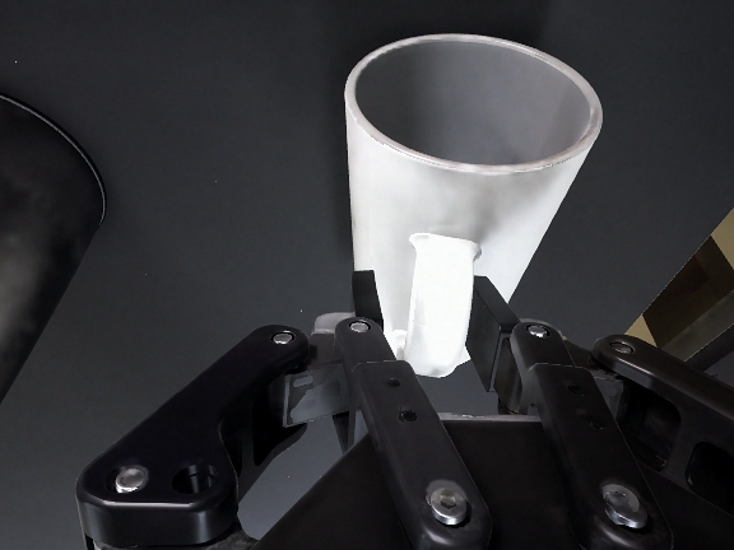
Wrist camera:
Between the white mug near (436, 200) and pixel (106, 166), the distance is 0.171 m.
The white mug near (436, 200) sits 0.154 m from the camera.
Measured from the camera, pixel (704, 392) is 0.106 m away.
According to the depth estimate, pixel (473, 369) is 0.369 m from the camera.
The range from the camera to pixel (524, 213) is 0.160 m.
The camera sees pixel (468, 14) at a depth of 0.193 m.
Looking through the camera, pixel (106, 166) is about 0.238 m away.
